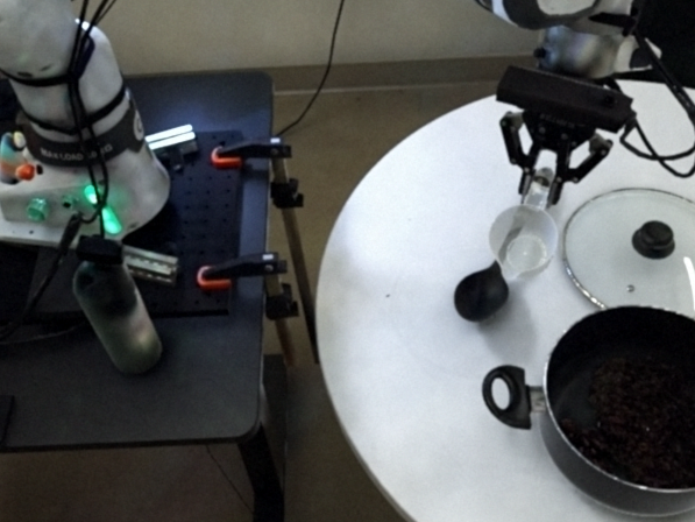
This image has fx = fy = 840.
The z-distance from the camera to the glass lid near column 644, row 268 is 115.1 cm.
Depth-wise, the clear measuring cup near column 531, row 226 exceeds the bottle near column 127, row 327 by 18.9 cm.
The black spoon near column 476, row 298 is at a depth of 116.7 cm.
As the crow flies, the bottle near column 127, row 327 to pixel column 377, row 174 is 56.1 cm.
